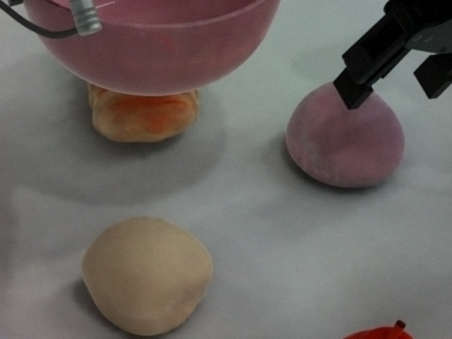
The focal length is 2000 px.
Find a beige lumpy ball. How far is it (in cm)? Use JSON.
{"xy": [138, 295], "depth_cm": 101.4}
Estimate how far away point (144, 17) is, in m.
1.124
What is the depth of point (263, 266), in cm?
108.7
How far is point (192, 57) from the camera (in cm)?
102.0
